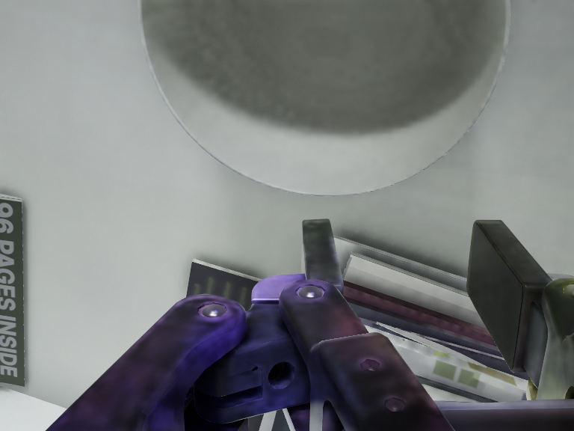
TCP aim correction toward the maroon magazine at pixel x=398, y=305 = right 4.7 centimeters and down 13.6 centimeters
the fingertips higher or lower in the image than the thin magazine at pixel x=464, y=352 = higher
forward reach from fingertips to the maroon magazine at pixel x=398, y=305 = 20.5 centimeters
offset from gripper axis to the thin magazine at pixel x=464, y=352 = right 8.8 centimeters and down 16.3 centimeters
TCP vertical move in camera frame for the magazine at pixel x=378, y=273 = down
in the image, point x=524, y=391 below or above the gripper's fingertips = below
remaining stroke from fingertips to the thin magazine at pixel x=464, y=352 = 19.2 centimeters
